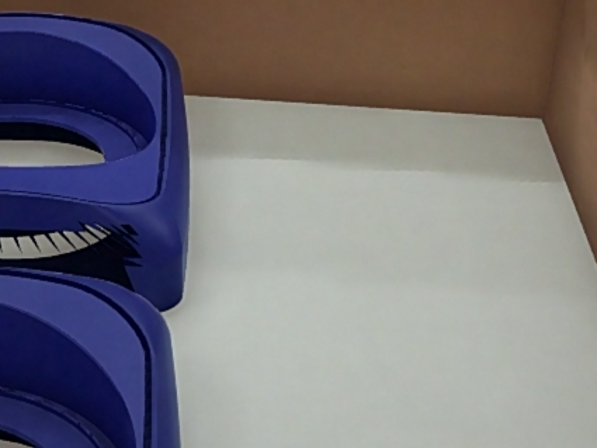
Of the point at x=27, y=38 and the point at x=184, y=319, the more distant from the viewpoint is the point at x=27, y=38.
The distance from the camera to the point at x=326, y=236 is 0.779 m.
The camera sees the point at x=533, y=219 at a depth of 0.803 m.
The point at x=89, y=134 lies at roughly 0.817 m from the camera.
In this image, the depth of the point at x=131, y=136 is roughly 0.813 m.
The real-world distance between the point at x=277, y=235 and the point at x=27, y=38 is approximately 0.167 m.
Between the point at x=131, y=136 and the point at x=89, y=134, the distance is 0.021 m.
